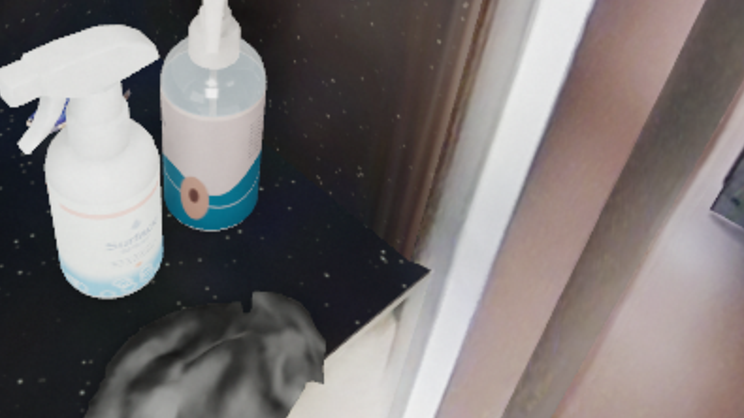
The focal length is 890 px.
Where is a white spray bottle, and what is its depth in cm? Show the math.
Location: (95, 211)
Endpoints: (53, 214), (159, 205)
Size in the image = √((159 − 53)² + (214 − 205)²) = 106 px
True size ≈ 6.1 cm
Depth = focal length × true size / size in the image = 890 × 6.1 / 106 = 51.2 cm
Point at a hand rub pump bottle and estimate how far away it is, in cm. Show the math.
Location: (215, 168)
Endpoints: (161, 134), (261, 134)
Size in the image = 261 − 161 = 100 px
True size ≈ 6.3 cm
Depth = focal length × true size / size in the image = 890 × 6.3 / 100 = 56.1 cm
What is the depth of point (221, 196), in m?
0.578
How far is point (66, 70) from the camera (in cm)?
44.2
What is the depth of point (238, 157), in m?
0.558
